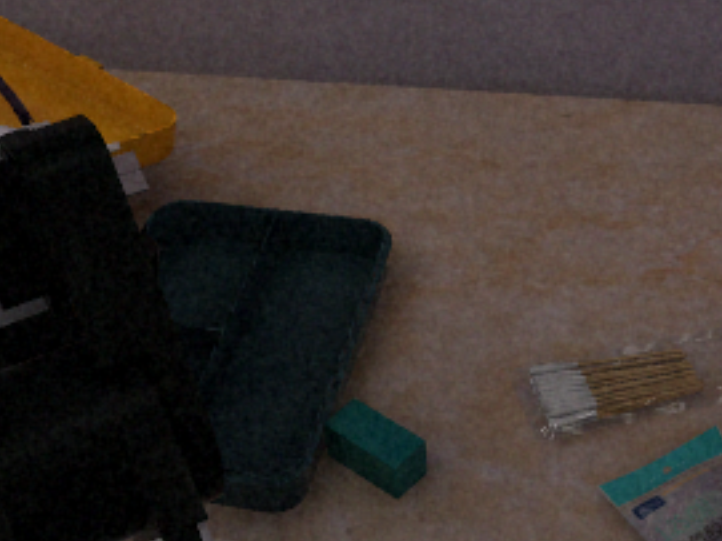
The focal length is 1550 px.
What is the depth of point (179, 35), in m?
1.131
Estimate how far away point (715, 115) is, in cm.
103.3
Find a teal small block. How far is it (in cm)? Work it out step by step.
Pixel: (395, 451)
Endpoints: (330, 418), (421, 476)
Size in pixels = √((421 - 330)² + (476 - 418)²) = 108 px
Actual size ≈ 5.7 cm
Distance from the camera = focal length × actual size / size in pixels = 1550 × 5.7 / 108 = 81.8 cm
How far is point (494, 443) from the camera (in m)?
0.842
